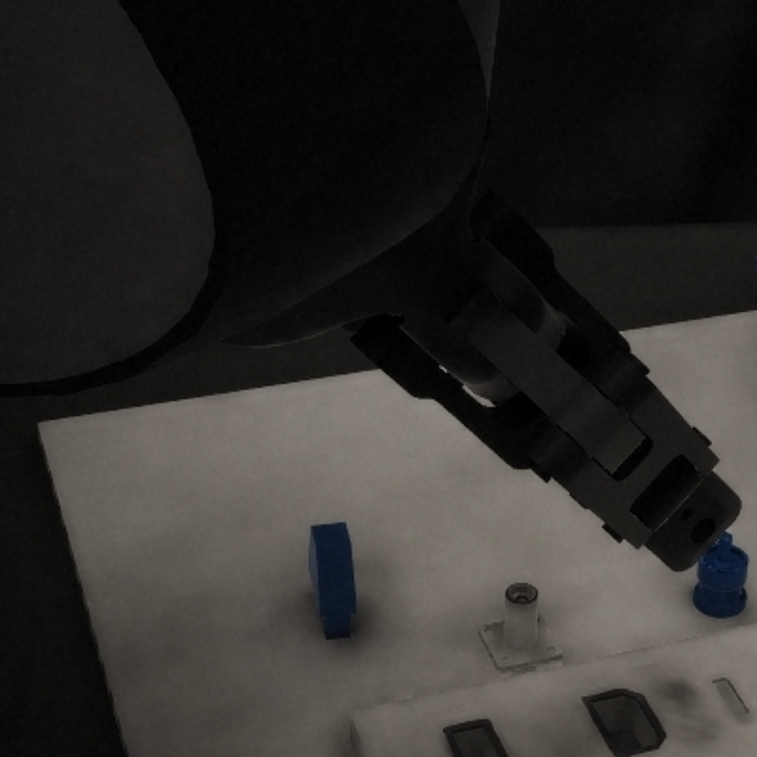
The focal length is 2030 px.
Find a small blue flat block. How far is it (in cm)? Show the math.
Position in the image: (324, 563)
Endpoints: (327, 524), (337, 637)
Size in pixels = √((337 - 327)² + (637 - 524)²) = 113 px
Physical size ≈ 2.9 cm
Depth = focal length × physical size / size in pixels = 2030 × 2.9 / 113 = 52.1 cm
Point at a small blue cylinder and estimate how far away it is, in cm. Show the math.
Position in the image: (714, 585)
Endpoints: (696, 573), (747, 576)
Size in pixels = √((747 - 696)² + (576 - 573)²) = 51 px
Physical size ≈ 1.3 cm
Depth = focal length × physical size / size in pixels = 2030 × 1.3 / 51 = 51.7 cm
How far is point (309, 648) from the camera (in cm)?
51.6
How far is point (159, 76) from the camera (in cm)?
15.4
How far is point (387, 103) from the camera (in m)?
0.17
